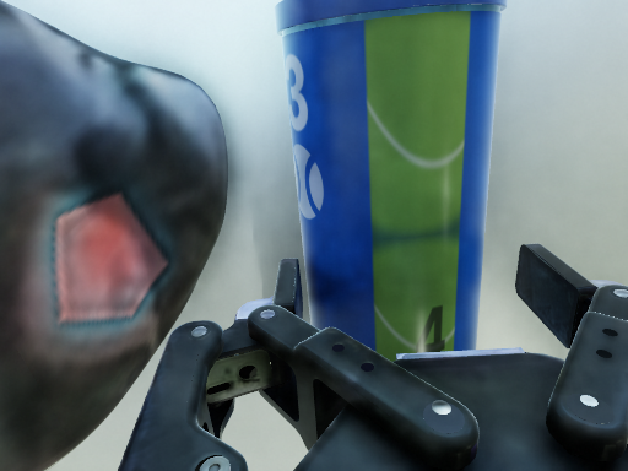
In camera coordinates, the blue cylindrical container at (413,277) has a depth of 13.0 cm.
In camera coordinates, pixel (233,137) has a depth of 18.5 cm.
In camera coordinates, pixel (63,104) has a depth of 13.6 cm.
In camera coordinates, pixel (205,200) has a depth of 17.8 cm.
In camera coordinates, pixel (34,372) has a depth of 12.8 cm.
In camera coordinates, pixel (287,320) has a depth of 11.1 cm.
